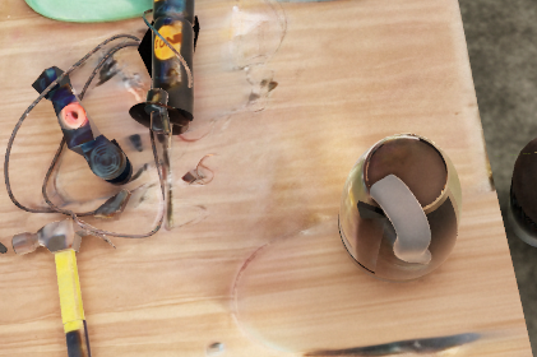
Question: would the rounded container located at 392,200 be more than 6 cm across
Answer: Yes.

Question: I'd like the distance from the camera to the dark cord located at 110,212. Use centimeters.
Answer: ~94.3 cm.

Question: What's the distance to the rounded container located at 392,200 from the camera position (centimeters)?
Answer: ~70.3 cm.

